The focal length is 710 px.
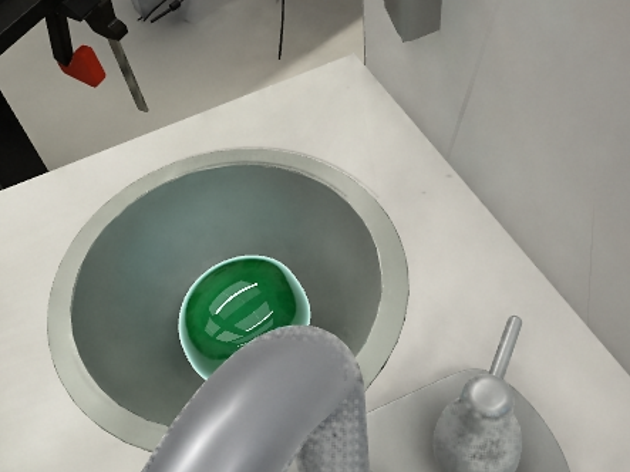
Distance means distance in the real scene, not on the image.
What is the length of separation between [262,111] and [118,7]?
6.027 ft

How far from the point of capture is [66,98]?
180.4 cm

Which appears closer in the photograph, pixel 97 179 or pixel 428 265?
pixel 428 265

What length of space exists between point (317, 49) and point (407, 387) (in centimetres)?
161.8

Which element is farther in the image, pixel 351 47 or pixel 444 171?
pixel 351 47

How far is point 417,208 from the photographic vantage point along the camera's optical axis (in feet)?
1.104

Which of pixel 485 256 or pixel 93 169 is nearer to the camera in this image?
pixel 485 256

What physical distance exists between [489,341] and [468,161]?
0.087 m

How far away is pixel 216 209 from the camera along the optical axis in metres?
0.381

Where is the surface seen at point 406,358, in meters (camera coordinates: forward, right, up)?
(0.290, 0.036, -0.049)

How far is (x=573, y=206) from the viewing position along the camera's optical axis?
0.269 m

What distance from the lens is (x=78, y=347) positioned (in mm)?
307

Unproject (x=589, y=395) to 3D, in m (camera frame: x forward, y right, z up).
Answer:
(0.276, 0.101, -0.059)

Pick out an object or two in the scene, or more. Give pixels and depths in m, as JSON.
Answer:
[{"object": "tap knob", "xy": [479, 424], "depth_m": 0.211}]

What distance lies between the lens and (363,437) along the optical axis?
0.169 metres

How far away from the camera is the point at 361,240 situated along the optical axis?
0.344 meters

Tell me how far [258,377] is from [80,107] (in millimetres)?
1801

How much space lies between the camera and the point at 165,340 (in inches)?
14.55
